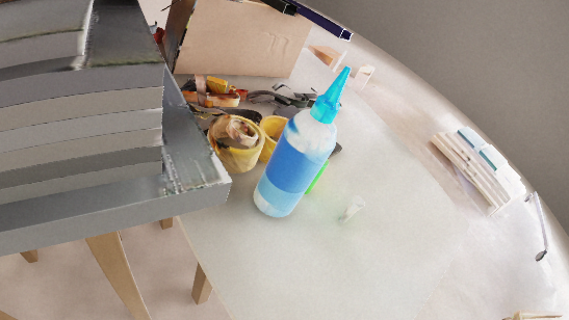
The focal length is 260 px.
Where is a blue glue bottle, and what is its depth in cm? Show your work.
Position in the image: (270, 196)
Edge pixels: (276, 142), (319, 171)
Apparent size = √((319 - 276)² + (171 - 142)²) = 52 px
Actual size ≈ 5.8 cm
Distance = focal length × actual size / apparent size = 260 × 5.8 / 52 = 29.0 cm
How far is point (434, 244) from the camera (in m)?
0.423
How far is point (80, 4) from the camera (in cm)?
14.0
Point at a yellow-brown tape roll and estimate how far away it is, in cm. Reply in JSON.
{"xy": [241, 130], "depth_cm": 40.5}
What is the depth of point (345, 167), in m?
0.493
